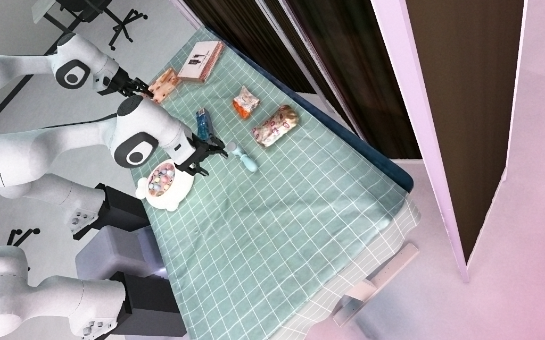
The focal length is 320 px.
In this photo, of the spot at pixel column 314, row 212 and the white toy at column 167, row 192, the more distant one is the white toy at column 167, row 192.
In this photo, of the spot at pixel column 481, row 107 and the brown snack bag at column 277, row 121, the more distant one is the brown snack bag at column 277, row 121.
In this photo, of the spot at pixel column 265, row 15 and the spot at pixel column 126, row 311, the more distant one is the spot at pixel column 265, row 15.
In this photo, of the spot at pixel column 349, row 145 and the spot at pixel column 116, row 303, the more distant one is the spot at pixel column 116, row 303.
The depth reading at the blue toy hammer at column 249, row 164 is 1.042 meters.
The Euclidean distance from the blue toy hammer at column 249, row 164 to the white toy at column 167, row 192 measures 0.343 meters.
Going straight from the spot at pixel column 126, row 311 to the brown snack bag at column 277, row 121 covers 0.791 meters.
